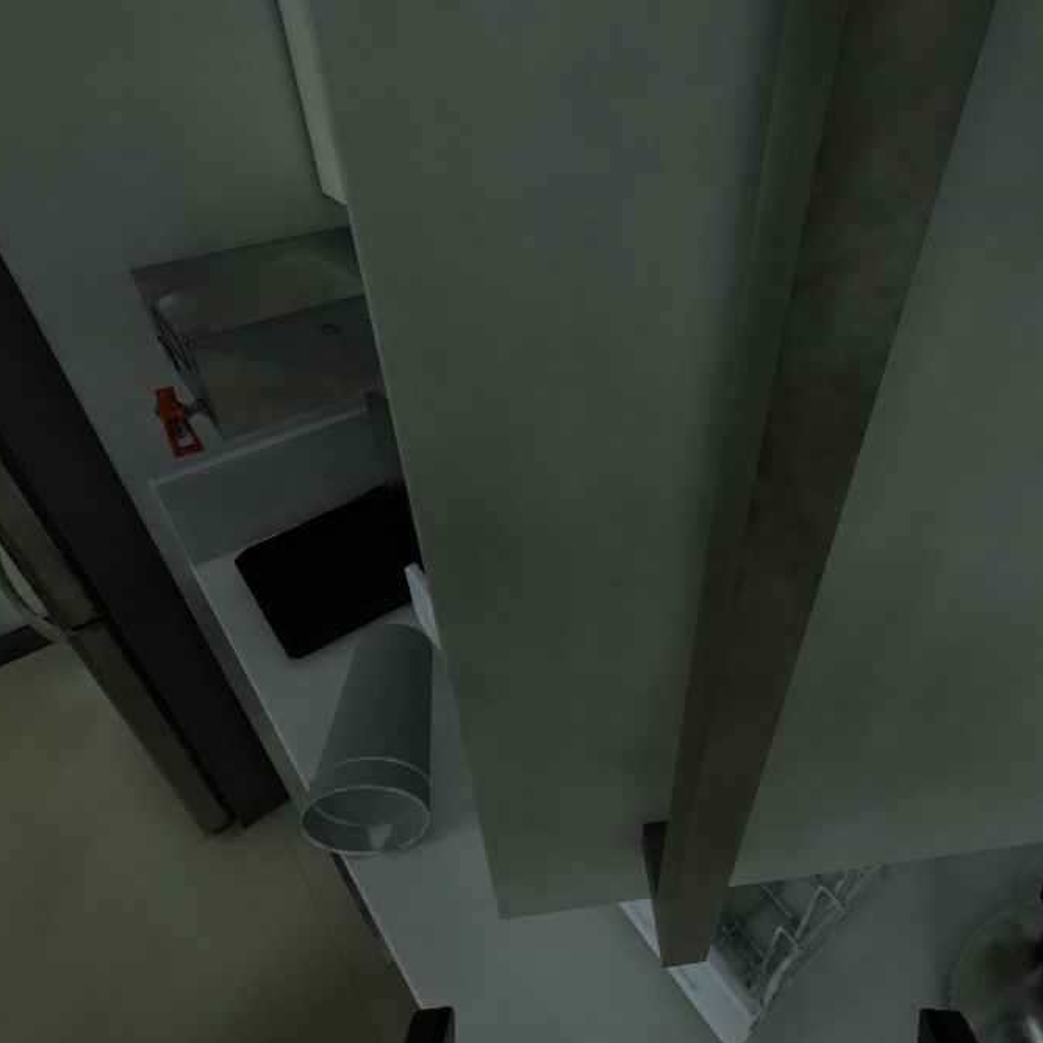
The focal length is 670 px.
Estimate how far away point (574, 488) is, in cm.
11.3
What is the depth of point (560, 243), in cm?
8.7
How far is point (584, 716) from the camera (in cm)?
15.5
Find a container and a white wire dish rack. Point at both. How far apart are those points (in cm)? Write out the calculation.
Container: pixel (394, 723), depth ≈ 68.3 cm
White wire dish rack: pixel (723, 987), depth ≈ 48.4 cm
Difference across the image ≈ 32.2 cm
Depth difference = 68.3 - 48.4 = 19.9 cm
Straight-line distance = √(difference across the image² + depth difference²) = √(32.2² + 19.9²) = 37.9 cm
